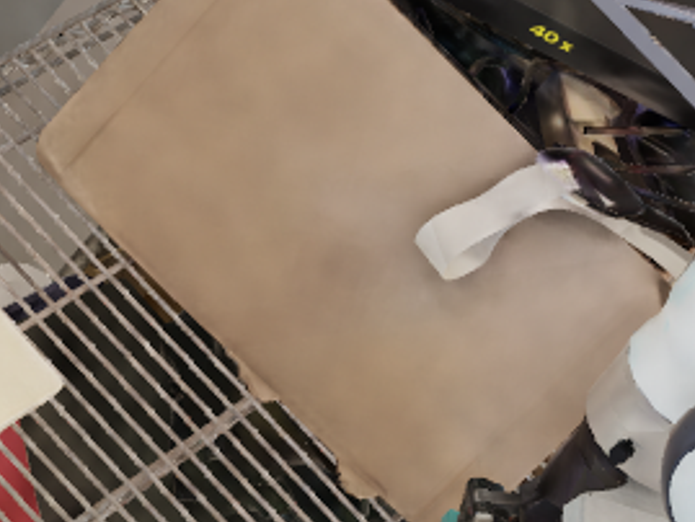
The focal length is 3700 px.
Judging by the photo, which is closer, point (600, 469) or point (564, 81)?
point (600, 469)

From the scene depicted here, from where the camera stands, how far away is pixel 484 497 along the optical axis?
209.5 cm

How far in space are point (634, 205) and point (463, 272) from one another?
111 mm

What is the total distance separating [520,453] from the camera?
2269 millimetres

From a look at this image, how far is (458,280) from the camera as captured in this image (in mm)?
2260

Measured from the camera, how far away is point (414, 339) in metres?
2.270

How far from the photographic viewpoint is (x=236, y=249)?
228.3 centimetres

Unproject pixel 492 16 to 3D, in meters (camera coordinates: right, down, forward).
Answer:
(0.089, -0.151, 2.280)

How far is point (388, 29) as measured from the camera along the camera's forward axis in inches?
88.77

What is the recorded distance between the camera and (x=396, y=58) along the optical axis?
7.395ft

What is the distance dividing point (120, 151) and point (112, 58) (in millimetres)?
58

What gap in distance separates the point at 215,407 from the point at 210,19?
48.3 centimetres

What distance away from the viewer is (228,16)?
226.9 centimetres

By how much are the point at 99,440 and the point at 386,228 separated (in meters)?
0.521

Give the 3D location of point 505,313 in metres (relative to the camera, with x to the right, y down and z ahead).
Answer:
(0.096, 0.032, 2.257)
